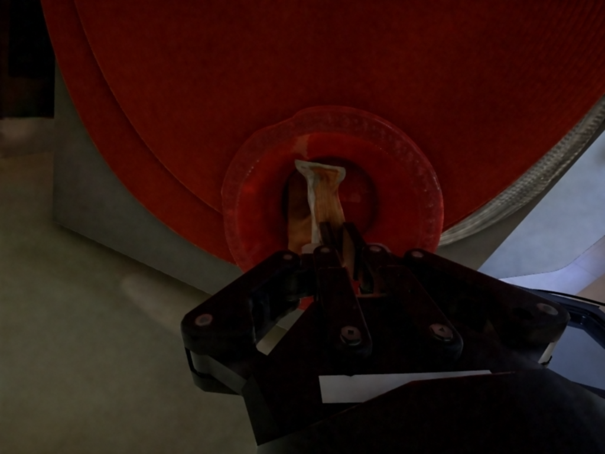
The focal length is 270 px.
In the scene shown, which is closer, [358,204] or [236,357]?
[236,357]

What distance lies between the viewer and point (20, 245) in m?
0.276

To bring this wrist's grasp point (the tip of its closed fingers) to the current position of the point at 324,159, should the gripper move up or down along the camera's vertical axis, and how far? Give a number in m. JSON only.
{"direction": "up", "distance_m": 0.060}

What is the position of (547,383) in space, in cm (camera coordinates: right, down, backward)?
(3.6, 2.3, -4.0)

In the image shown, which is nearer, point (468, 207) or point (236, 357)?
point (236, 357)

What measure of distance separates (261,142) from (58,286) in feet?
0.858

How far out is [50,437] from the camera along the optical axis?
183mm

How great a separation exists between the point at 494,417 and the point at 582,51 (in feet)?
0.784

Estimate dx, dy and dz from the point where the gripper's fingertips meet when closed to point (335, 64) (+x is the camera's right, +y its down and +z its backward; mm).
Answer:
(2, -119, -10)

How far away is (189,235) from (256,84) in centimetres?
14.8

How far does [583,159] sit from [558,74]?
435 millimetres

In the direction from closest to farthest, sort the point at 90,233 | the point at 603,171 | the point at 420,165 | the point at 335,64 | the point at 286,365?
the point at 286,365, the point at 420,165, the point at 335,64, the point at 90,233, the point at 603,171

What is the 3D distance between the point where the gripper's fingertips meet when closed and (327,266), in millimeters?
63

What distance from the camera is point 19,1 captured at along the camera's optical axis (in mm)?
279

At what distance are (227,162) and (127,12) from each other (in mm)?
120

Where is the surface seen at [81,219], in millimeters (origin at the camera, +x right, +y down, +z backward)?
(-247, -8, -299)

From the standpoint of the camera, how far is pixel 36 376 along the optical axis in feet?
0.669

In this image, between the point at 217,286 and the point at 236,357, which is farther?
the point at 217,286

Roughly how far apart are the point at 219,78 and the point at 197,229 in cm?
13.2

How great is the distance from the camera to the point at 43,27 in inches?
12.20

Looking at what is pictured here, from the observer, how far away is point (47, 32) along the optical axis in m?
0.316

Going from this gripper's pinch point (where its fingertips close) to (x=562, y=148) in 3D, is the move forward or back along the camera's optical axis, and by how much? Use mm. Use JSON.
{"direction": "forward", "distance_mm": 21}

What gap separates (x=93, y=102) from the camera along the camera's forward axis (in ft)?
0.737

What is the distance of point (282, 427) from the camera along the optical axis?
0.057 metres

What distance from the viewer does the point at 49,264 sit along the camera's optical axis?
275 mm

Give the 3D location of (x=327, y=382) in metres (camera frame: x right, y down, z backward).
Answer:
(0.006, 0.038, -0.066)

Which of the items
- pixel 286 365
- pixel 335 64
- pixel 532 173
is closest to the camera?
pixel 286 365
